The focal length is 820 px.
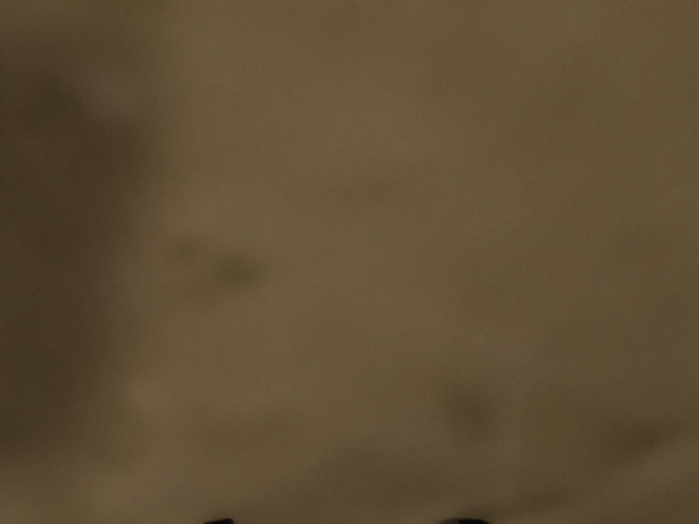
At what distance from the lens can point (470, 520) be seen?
0.305 ft
